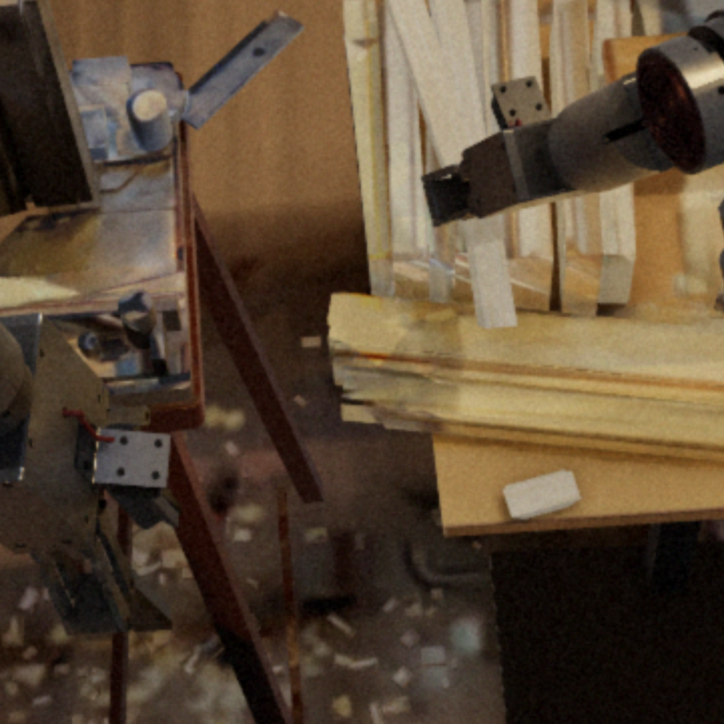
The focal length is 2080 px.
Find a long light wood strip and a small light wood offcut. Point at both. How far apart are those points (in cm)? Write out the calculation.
Long light wood strip: pixel (456, 141), depth ≈ 131.9 cm
Small light wood offcut: pixel (532, 500), depth ≈ 137.2 cm
Offset in the image plane ≈ 24.1 cm
Depth offset = 137.2 - 131.9 = 5.3 cm
Straight-line distance = √(offset in the image plane² + depth offset²) = √(24.1² + 5.3²) = 24.7 cm
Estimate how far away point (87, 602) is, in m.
1.001
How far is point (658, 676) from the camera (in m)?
2.125
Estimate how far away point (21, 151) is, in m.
1.290
